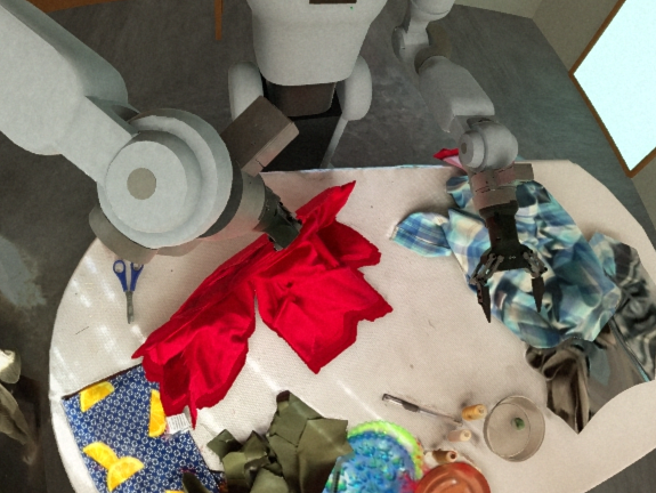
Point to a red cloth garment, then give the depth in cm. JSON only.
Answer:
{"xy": [324, 314], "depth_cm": 72.2}

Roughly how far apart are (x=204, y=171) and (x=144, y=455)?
537 millimetres

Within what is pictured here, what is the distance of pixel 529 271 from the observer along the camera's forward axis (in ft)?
2.19

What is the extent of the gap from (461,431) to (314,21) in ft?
2.20

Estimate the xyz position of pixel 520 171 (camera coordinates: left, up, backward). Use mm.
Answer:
(-290, 112, -588)

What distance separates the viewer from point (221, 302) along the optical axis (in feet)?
2.30

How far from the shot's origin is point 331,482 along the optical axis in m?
0.60

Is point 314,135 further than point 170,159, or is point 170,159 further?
point 314,135

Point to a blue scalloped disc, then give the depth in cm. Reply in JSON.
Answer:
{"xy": [386, 465], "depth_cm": 62.6}

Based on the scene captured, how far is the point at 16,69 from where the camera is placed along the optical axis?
0.661 feet

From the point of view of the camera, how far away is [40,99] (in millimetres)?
210

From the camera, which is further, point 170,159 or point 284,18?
point 284,18

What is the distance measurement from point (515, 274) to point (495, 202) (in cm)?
20.0

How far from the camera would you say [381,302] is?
29.26 inches

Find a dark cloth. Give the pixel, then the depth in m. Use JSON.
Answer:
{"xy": [598, 362], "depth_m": 0.700}

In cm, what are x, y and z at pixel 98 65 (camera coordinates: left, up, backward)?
(15.7, 12.0, -24.2)

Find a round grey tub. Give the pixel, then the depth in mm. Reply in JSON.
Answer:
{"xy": [502, 430], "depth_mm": 673}

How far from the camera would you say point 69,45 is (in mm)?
218

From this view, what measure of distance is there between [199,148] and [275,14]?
0.40 m

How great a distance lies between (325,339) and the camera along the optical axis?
70.5 centimetres

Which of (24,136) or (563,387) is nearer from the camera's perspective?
(24,136)
